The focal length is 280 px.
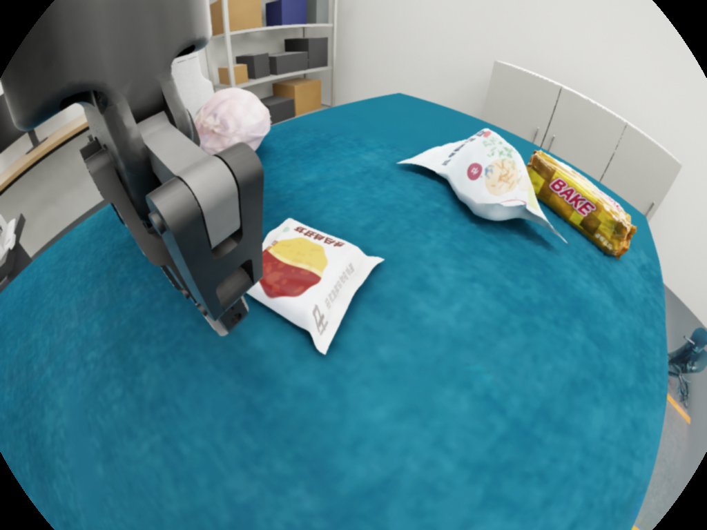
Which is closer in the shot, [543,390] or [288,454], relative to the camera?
[288,454]

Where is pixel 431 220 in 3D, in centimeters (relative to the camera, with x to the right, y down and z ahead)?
(7.9, -4.5, 27.0)

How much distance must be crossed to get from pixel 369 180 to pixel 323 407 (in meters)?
0.251

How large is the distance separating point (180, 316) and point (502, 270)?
27.9cm

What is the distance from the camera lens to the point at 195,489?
0.105 metres

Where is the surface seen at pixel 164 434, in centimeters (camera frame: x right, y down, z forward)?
(-12.2, 11.0, 12.5)

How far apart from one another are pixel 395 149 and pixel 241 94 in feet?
0.753

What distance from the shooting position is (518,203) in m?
0.228

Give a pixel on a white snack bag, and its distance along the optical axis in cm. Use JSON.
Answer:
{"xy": [482, 171], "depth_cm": 26.3}

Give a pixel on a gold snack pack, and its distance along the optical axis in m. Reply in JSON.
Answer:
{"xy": [592, 220], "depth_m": 0.255}

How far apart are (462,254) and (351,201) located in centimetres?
12.6

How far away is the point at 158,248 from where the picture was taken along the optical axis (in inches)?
3.03

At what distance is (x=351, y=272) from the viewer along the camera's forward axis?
207 mm

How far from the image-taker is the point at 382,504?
0.366 ft

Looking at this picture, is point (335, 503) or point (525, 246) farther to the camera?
point (525, 246)

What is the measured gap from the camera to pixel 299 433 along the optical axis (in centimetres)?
13.9

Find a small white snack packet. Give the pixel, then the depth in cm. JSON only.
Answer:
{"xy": [305, 267], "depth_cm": 19.1}

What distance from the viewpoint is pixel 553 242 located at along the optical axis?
0.857 ft

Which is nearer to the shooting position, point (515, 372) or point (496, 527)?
point (496, 527)

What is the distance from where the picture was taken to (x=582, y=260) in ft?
0.803
